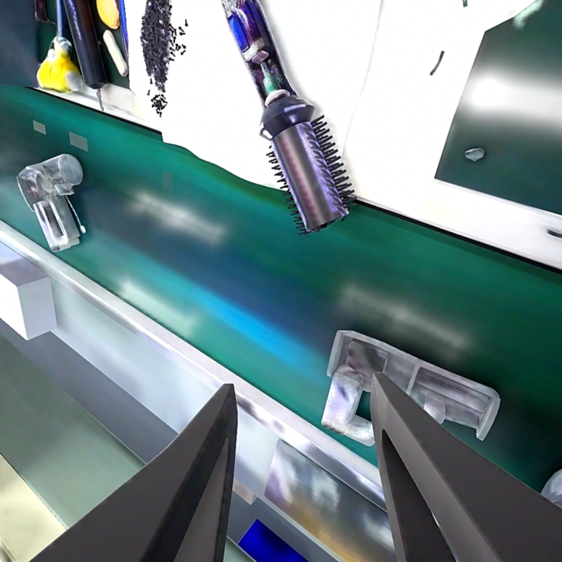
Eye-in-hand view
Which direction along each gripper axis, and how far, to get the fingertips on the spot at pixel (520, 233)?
Right by 242 millimeters / down by 70 millimeters / forward by 306 millimeters
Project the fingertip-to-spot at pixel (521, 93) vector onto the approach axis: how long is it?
334 millimeters
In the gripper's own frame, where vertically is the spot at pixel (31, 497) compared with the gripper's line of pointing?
Down by 65 millimeters
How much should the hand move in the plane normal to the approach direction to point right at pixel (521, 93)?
Right by 218 millimeters / up by 63 millimeters
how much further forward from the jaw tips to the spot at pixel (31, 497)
8 millimeters
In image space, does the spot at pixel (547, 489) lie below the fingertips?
Yep
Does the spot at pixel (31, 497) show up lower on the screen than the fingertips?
Yep
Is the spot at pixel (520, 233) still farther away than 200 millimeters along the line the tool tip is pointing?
Yep
